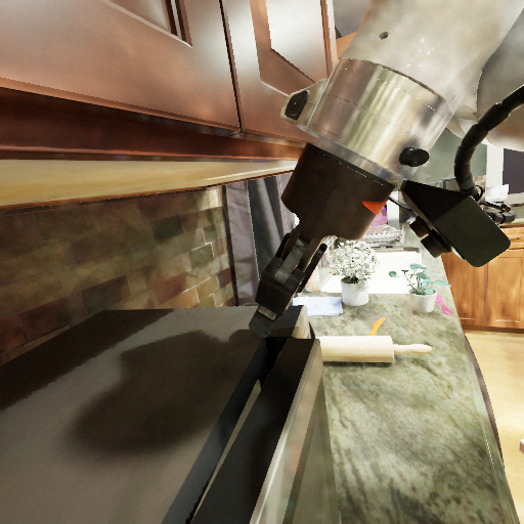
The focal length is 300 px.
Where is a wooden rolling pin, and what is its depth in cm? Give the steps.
Position in the image: (349, 351)
Endpoints: (374, 335), (374, 362)
Apparent span = 362 − 335 = 27 px
True span ≈ 6.3 cm
Depth = focal length × true span / apparent span = 300 × 6.3 / 27 = 70.0 cm
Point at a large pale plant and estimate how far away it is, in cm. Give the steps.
Position in the image: (350, 290)
Endpoints: (347, 304), (360, 241)
Apparent span = √((360 − 347)² + (304 − 241)²) = 64 px
True span ≈ 24.0 cm
Depth = focal length × true span / apparent span = 300 × 24.0 / 64 = 112.5 cm
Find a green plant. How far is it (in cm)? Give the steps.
Position in the image: (419, 294)
Endpoints: (404, 275), (434, 299)
Apparent span = √((434 − 404)² + (299 − 275)²) = 38 px
True span ≈ 11.7 cm
Depth = focal length × true span / apparent span = 300 × 11.7 / 38 = 92.4 cm
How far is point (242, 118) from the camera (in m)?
0.275
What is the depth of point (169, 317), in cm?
42.7
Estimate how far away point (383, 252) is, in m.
1.856
